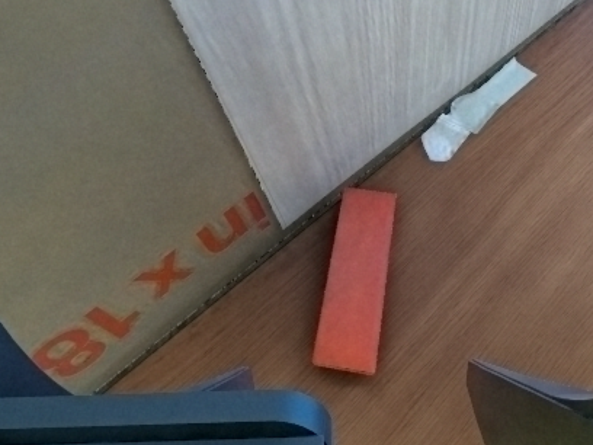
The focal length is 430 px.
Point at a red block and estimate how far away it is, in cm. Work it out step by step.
Position in the image: (361, 245)
Endpoints: (343, 370), (368, 190)
Apparent span = √((368 - 343)² + (370 - 190)²) = 182 px
Real span ≈ 8.7 cm
Distance from the camera = focal length × real span / apparent span = 430 × 8.7 / 182 = 20.6 cm
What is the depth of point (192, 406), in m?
0.038
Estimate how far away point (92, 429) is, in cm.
3.7
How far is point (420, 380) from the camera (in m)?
0.198
